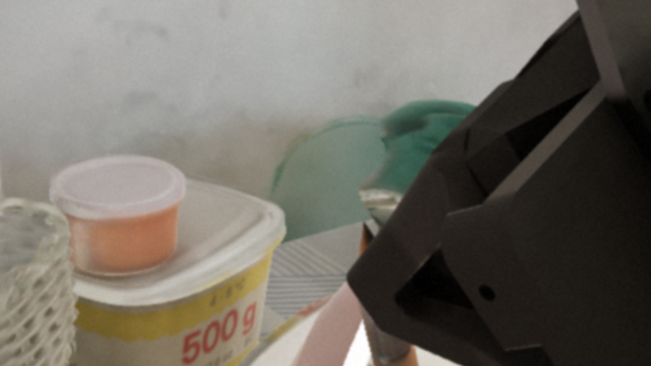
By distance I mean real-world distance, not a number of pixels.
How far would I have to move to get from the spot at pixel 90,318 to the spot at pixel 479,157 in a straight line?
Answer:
approx. 50.9 cm
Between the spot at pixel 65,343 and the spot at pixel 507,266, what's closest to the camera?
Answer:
the spot at pixel 507,266
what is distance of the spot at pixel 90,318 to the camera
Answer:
approx. 68.6 cm
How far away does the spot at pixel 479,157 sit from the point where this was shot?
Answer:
approx. 20.1 cm
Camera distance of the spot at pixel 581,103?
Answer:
approx. 18.6 cm
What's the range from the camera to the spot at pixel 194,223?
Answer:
approx. 74.0 cm
